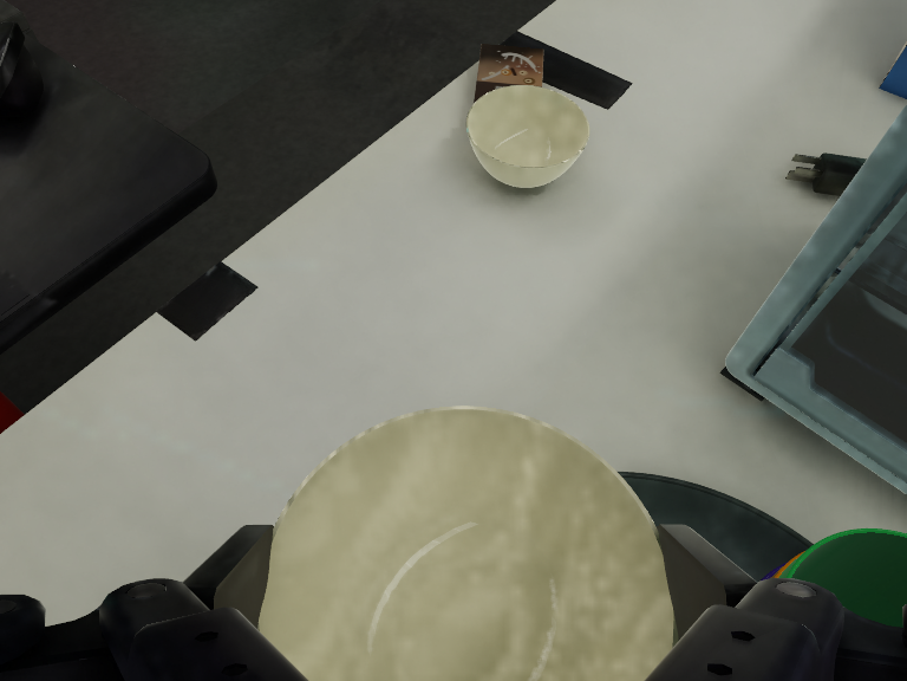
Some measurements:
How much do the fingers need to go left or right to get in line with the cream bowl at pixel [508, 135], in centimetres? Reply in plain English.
Lining my fingers up with the cream bowl at pixel [508, 135] takes a sideways move of 3.7 centimetres right.
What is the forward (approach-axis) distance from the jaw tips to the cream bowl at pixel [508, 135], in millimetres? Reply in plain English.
Along where the gripper points, the separation between its tips and the cream bowl at pixel [508, 135] is 342 millimetres.
